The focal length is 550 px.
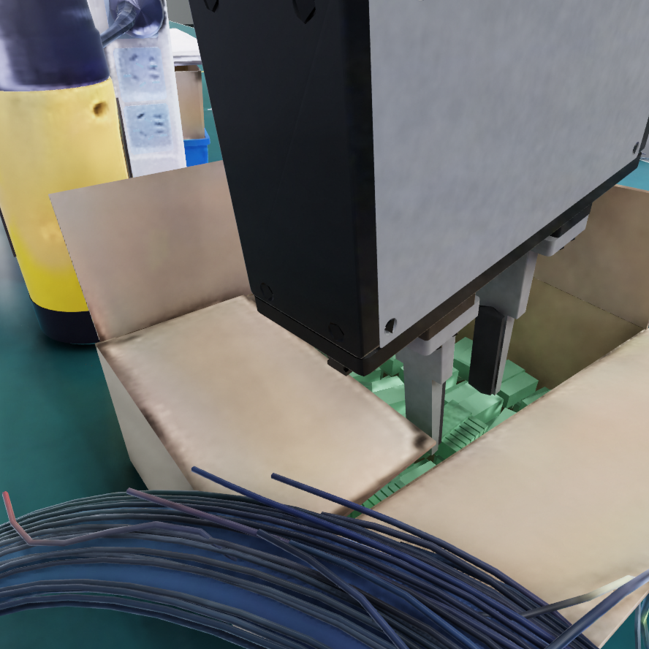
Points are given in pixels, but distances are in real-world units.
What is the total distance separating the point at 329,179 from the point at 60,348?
30.7cm

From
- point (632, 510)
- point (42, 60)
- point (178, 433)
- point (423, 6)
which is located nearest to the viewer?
point (423, 6)

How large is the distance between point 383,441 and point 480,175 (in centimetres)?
9.1

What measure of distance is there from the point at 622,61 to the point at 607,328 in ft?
0.485

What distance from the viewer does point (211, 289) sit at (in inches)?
10.30

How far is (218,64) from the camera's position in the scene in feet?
0.374

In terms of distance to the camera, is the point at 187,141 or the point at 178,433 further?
the point at 187,141

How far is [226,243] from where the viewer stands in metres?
0.266

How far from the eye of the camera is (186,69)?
650mm

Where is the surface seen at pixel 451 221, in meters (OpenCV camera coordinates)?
(0.030, -0.024, 0.131)

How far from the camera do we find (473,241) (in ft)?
0.469

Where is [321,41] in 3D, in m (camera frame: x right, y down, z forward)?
(-0.001, -0.046, 0.090)

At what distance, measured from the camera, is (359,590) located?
0.111 metres

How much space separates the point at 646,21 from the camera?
161mm

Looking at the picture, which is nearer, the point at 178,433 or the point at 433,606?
the point at 433,606

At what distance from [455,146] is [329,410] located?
10.5cm

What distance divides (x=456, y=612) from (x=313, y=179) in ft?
0.297

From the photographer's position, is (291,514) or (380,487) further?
(380,487)

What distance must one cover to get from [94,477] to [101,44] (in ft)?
0.747

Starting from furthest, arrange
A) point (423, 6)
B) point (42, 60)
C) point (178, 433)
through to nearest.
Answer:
point (42, 60)
point (178, 433)
point (423, 6)

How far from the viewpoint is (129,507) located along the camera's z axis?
0.160 m

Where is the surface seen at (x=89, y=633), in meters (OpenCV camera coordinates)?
(-0.088, 0.116, 0.201)

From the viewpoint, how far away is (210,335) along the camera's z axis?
0.235 metres
